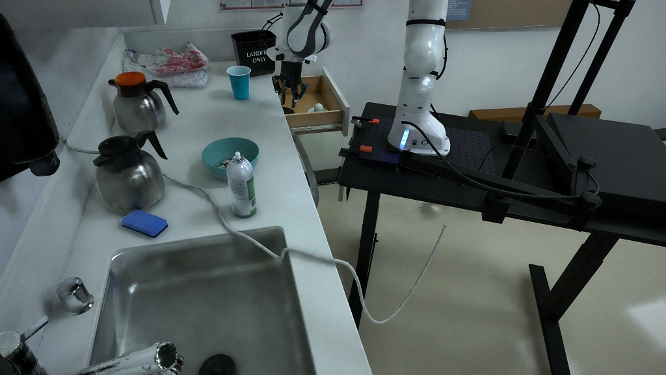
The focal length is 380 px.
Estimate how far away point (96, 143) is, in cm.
119.7
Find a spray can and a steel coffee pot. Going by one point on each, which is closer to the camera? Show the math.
Spray can: pixel (242, 200), depth ~ 100.4 cm
Steel coffee pot: pixel (137, 104), depth ~ 128.1 cm
Compare the depths: 100.4 < 128.1
Closer to the camera: spray can
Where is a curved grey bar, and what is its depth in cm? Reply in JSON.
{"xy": [313, 180], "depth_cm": 131.9}
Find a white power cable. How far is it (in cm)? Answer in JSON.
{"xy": [208, 194], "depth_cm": 109.6}
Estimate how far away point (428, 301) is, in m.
1.888
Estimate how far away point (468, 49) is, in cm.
222.4
